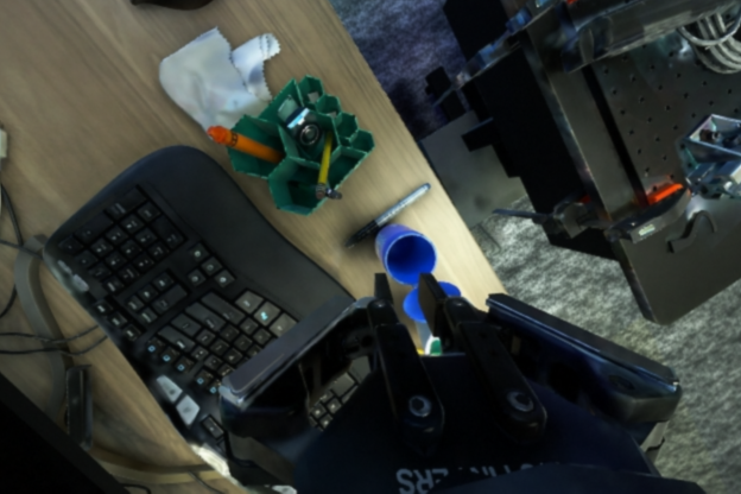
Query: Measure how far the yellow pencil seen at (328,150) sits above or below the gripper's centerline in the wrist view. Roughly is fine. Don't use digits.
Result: Nine centimetres up
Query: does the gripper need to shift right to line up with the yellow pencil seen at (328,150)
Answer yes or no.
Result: No
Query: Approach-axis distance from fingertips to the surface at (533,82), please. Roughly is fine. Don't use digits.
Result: Thirty-one centimetres
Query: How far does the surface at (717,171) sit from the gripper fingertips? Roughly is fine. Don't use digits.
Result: Forty-one centimetres
